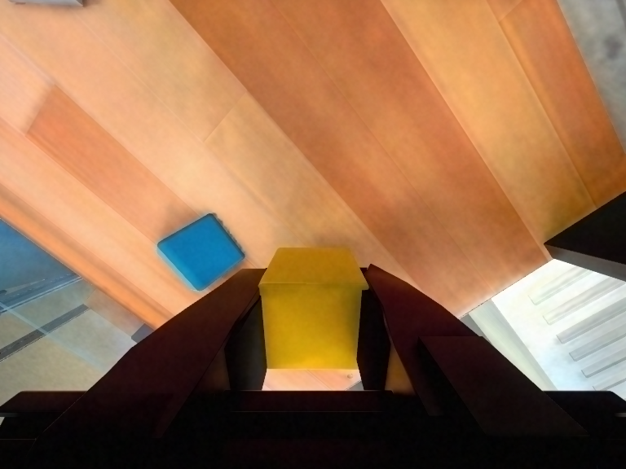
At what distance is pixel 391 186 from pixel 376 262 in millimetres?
40

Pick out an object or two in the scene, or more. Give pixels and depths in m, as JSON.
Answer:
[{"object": "blue block", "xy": [193, 245], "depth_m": 0.092}, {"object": "yellow block", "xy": [322, 279], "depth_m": 0.053}]

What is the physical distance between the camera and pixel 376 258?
10.6 cm

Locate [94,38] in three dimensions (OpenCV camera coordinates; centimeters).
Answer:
(-8.9, -8.0, 8.0)

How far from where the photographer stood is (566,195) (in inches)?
3.74

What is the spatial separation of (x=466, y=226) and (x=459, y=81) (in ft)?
0.215

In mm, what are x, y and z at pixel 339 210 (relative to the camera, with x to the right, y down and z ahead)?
(13, -12, 99)

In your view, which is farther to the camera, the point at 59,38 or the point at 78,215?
the point at 78,215

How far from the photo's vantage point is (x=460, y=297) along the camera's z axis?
0.368ft

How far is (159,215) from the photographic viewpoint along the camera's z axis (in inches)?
3.98

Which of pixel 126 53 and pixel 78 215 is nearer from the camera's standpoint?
pixel 126 53

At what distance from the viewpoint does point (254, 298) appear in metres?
0.047

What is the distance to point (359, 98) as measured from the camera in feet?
0.278

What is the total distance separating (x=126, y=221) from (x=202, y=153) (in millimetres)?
56

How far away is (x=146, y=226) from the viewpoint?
4.05 inches

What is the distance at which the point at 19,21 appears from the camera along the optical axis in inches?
3.10

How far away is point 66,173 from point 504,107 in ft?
0.675
